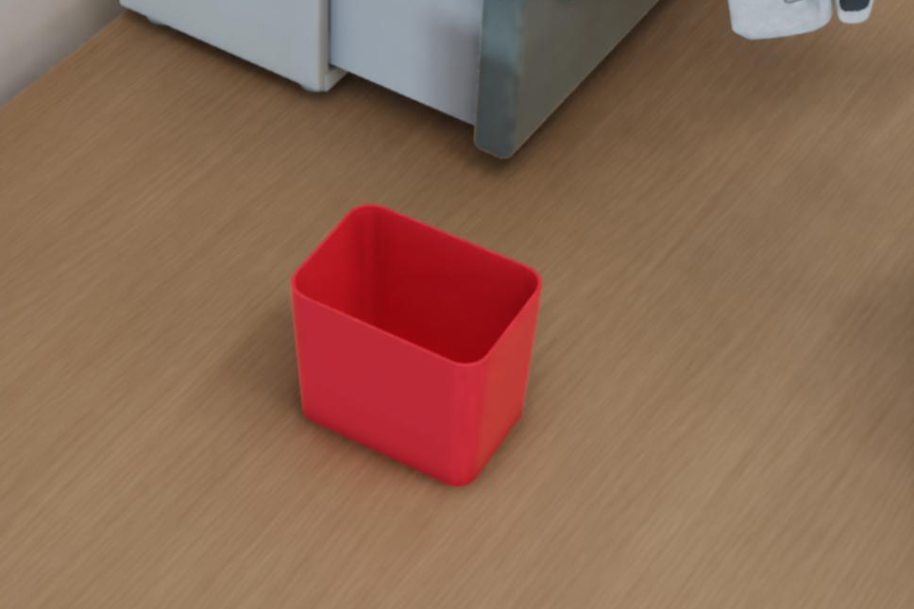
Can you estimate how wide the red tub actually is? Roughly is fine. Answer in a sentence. I'd put it at 7 inches.
